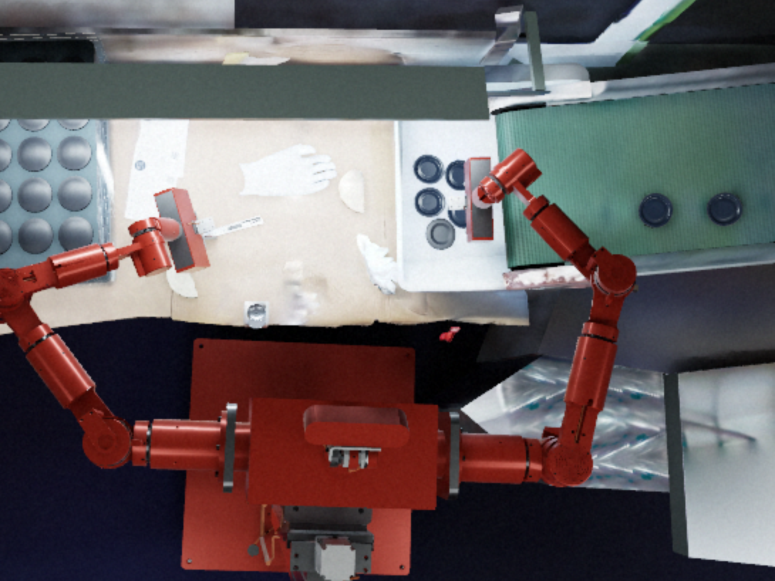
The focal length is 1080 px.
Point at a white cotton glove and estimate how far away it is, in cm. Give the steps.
Pixel: (283, 176)
Edge pixels: (242, 169), (329, 169)
Size in pixels = 329 - 242 = 87 px
Actual size: about 18.7 cm
Distance from the camera = focal length * actual size / size in pixels = 1080 * 18.7 / 87 = 232.1 cm
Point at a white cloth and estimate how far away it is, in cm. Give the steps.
Pixel: (383, 279)
Edge pixels: (373, 243), (390, 294)
Size in pixels = sqrt((390 - 373)^2 + (294 - 243)^2) = 54 px
Actual size: about 11.4 cm
Distance from the camera = focal length * actual size / size in pixels = 1080 * 11.4 / 54 = 228.0 cm
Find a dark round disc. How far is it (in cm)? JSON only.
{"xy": [433, 169], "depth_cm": 231.8}
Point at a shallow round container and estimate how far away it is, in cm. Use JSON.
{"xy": [438, 227], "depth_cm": 230.0}
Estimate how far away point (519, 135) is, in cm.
213.7
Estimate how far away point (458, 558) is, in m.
2.94
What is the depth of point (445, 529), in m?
2.95
